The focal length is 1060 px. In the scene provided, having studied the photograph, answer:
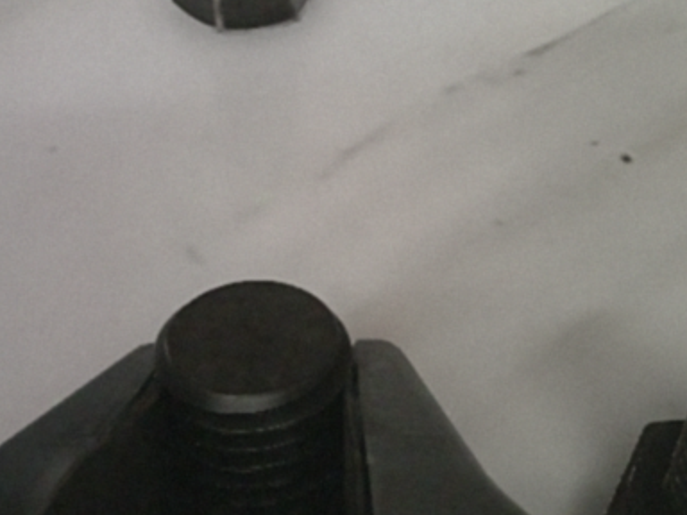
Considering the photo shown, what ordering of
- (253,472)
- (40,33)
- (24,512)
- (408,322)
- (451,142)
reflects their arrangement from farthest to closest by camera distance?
(40,33) → (451,142) → (408,322) → (253,472) → (24,512)

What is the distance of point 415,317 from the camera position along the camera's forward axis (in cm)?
13.7

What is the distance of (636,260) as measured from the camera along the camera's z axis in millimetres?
144

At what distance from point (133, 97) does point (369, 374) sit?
0.10 m

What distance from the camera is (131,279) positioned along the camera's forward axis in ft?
0.47

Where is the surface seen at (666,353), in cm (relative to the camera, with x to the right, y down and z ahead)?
(4.0, 1.2, 13.2)

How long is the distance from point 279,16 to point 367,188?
4.6 cm

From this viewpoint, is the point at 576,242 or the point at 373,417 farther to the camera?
the point at 576,242

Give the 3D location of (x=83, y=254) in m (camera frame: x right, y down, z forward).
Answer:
(-0.036, 0.000, 0.146)

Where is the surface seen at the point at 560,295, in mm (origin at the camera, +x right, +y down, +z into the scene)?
(29, 5, 139)

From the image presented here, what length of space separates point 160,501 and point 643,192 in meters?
0.10

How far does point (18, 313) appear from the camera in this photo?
13.9cm

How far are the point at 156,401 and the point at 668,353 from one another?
0.08 m

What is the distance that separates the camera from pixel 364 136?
0.16 meters

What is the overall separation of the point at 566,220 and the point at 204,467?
0.269 ft

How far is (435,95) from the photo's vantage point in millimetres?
171

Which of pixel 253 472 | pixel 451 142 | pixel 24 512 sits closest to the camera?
pixel 24 512

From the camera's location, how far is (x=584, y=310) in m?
0.14

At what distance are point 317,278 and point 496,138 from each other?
0.131 ft

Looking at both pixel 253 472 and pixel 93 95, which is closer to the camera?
pixel 253 472

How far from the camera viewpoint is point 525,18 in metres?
0.19

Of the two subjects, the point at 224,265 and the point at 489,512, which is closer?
the point at 489,512

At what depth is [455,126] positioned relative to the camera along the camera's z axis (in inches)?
6.51
